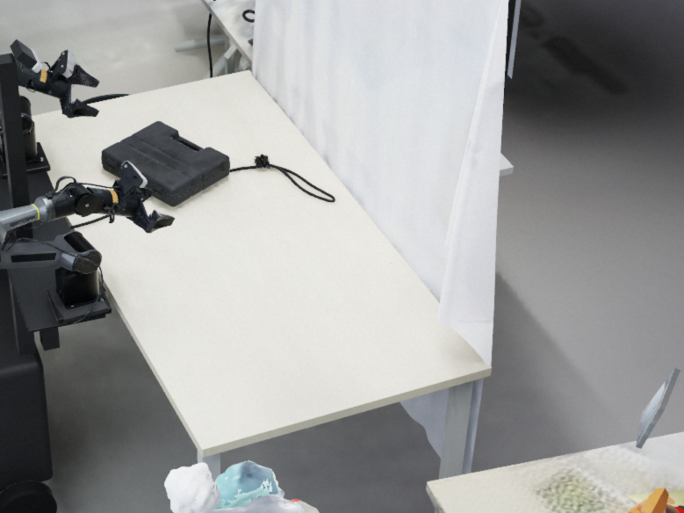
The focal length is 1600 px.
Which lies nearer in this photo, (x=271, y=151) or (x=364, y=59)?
(x=364, y=59)

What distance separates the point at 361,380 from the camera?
3.571m

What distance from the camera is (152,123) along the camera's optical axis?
4349 millimetres

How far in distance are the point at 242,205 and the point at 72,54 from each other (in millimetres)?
567

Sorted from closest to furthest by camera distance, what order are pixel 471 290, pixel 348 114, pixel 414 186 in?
pixel 471 290 < pixel 414 186 < pixel 348 114

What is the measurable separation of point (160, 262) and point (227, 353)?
37.2 centimetres

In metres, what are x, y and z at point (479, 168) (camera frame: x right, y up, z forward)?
(0.289, 0.185, 3.362)

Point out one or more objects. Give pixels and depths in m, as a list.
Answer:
- black case [166, 175]: 4.044 m

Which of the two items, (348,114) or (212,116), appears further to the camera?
(212,116)

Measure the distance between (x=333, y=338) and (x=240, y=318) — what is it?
0.226 m

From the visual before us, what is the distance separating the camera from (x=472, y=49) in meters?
3.351

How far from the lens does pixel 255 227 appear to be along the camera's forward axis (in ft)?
13.129

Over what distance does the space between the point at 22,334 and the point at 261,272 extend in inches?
23.64

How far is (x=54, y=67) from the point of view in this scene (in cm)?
400.0

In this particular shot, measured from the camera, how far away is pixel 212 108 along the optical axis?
4420 millimetres

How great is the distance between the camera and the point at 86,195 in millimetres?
3509

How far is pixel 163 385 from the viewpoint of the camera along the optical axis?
11.610 ft

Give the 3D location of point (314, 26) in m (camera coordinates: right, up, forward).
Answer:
(-0.069, 0.585, 4.088)
